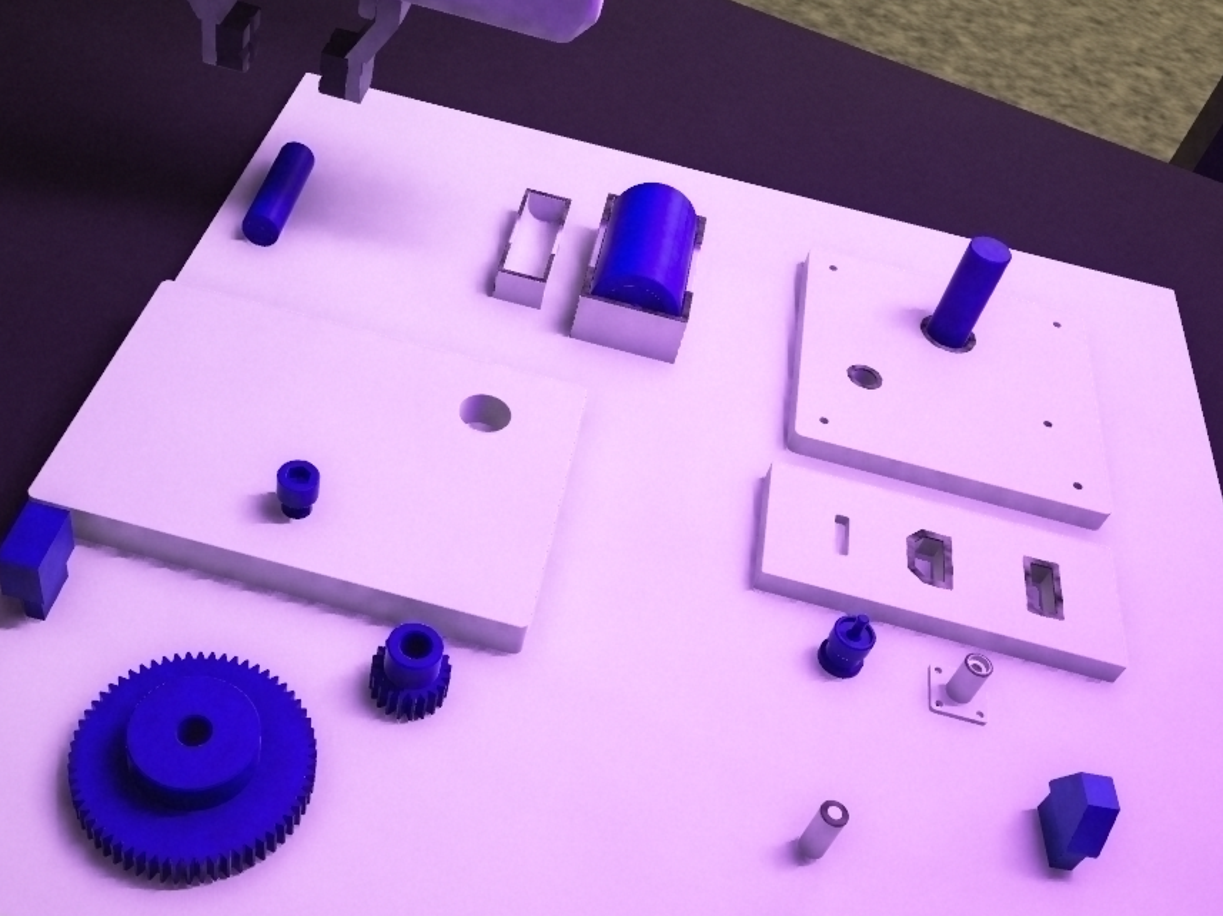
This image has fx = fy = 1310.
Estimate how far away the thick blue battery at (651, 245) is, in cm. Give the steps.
Physical size: about 3.2 cm
Edges: (605, 234), (690, 255)
Size in the image = sqrt((690 - 605)^2 + (255 - 234)^2) = 88 px
Depth = focal length * physical size / size in the image = 1310 * 3.2 / 88 = 47.6 cm
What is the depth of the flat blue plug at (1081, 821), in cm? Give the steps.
Physical size: about 2.2 cm
Edges: (1072, 774), (1088, 857)
Size in the image = sqrt((1088 - 1072)^2 + (857 - 774)^2) = 85 px
Depth = focal length * physical size / size in the image = 1310 * 2.2 / 85 = 33.9 cm
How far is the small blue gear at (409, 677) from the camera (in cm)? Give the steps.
Physical size: about 2.6 cm
Edges: (405, 713), (417, 622)
Size in the image = sqrt((417 - 405)^2 + (713 - 622)^2) = 92 px
Depth = focal length * physical size / size in the image = 1310 * 2.6 / 92 = 37.0 cm
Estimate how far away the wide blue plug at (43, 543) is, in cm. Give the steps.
Physical size: about 2.7 cm
Edges: (15, 597), (62, 509)
Size in the image = sqrt((62 - 15)^2 + (597 - 509)^2) = 100 px
Depth = focal length * physical size / size in the image = 1310 * 2.7 / 100 = 35.4 cm
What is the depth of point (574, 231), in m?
0.524
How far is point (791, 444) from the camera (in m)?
0.456
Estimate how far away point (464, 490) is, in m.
0.404
